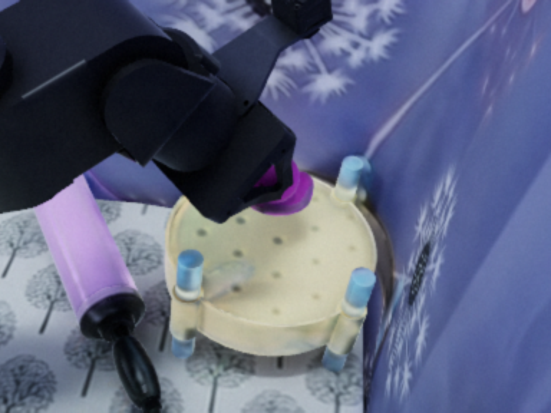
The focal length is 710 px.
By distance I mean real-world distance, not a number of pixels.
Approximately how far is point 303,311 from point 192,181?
0.14 metres

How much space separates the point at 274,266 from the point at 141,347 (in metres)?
0.11

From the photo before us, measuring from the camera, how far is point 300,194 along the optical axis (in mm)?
494

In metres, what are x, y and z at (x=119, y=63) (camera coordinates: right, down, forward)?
(-0.067, -0.061, 0.304)

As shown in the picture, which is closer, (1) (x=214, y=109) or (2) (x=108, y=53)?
(2) (x=108, y=53)

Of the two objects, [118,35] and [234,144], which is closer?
[118,35]

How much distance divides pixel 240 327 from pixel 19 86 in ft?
0.78

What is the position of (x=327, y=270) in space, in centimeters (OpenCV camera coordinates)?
(3.8, 4.7, 51.6)

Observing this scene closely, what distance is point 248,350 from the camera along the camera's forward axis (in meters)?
0.49

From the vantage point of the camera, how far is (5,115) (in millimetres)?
284

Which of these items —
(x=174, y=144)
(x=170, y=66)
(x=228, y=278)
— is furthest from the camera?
(x=228, y=278)

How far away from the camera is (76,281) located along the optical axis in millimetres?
506

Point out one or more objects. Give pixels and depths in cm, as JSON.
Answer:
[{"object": "purple hand pump", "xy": [79, 243], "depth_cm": 52.3}, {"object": "cream round peg stool", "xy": [283, 263], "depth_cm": 51.5}, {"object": "magenta toy", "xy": [302, 188], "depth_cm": 49.5}]

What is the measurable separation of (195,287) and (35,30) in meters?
0.21

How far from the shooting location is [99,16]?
12.12 inches

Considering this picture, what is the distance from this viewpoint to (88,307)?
49.1cm

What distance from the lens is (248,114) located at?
1.274ft

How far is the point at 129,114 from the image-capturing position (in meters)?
0.31
